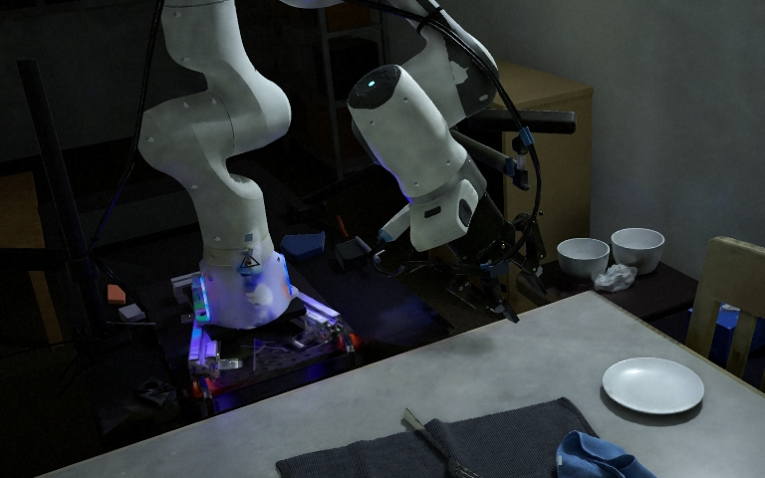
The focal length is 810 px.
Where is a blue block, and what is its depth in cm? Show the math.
Location: (299, 250)
Opposite edges: (280, 250), (323, 245)
Size in pixels = √((323 − 280)² + (250 − 245)²) = 43 px
True size ≈ 9.3 cm
Depth = focal length × true size ÷ size in pixels = 810 × 9.3 ÷ 43 = 175.2 cm
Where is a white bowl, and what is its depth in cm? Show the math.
Location: (634, 245)
Opposite edges: (612, 251), (662, 251)
Size in pixels = 662 − 612 = 50 px
True size ≈ 12.4 cm
Depth = focal length × true size ÷ size in pixels = 810 × 12.4 ÷ 50 = 200.9 cm
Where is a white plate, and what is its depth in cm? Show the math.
Location: (643, 395)
Opposite edges: (602, 385), (704, 385)
Size in pixels = 704 − 602 = 102 px
True size ≈ 14.0 cm
Depth = focal length × true size ÷ size in pixels = 810 × 14.0 ÷ 102 = 111.2 cm
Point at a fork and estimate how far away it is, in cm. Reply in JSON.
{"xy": [453, 466], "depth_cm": 102.9}
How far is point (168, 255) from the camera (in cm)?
181.0
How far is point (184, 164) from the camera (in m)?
1.222
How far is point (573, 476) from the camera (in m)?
0.973
